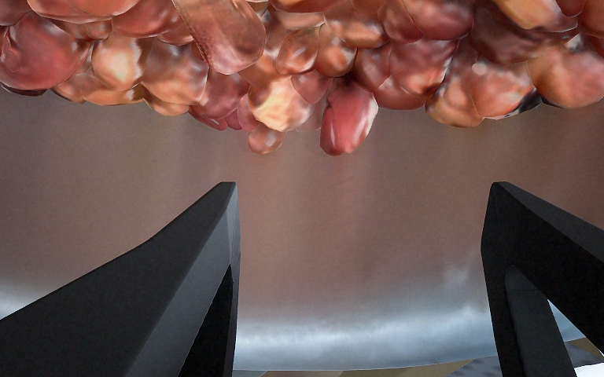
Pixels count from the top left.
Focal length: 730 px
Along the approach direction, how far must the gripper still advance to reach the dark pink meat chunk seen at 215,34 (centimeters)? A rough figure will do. About 12 cm
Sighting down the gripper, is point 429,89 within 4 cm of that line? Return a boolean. False
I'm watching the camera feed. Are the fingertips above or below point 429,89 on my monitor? Below
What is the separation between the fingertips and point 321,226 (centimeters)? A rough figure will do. About 15 cm
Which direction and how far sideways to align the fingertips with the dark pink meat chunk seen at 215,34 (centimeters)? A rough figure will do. Left by 4 cm
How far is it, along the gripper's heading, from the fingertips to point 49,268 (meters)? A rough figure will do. About 0.09 m
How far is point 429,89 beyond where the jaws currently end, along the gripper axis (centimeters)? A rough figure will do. About 14 cm
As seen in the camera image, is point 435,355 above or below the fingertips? Below
